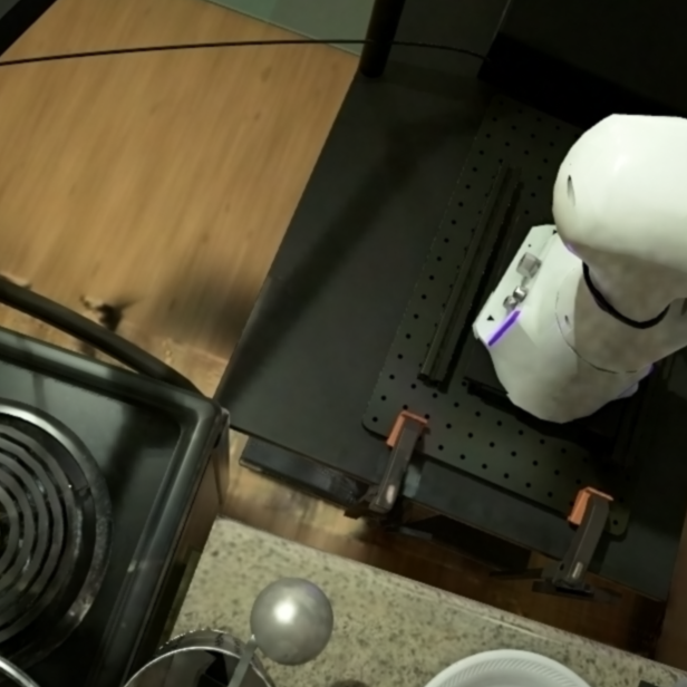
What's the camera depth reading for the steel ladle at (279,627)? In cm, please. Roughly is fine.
52
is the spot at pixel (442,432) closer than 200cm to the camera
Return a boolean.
True
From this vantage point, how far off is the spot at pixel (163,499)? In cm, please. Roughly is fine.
68
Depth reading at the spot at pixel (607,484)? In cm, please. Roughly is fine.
85
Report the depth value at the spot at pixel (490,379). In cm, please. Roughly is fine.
83
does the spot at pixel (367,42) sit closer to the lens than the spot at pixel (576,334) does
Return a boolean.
False
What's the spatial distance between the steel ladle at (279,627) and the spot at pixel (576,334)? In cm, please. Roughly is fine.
35
